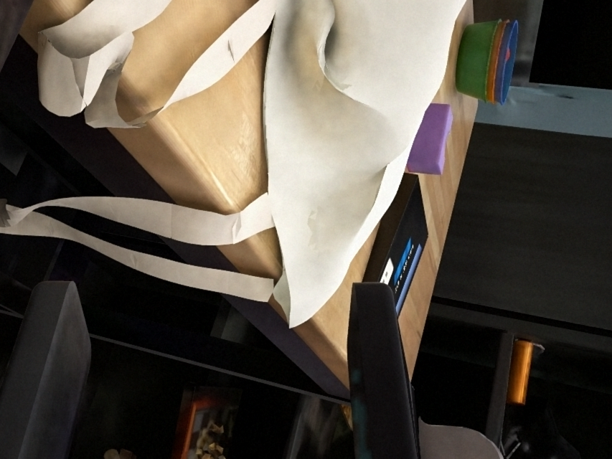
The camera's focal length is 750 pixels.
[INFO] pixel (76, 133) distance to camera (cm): 43.4
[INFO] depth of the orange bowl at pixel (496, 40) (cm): 105.5
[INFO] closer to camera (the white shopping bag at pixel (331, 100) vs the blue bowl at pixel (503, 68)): white shopping bag
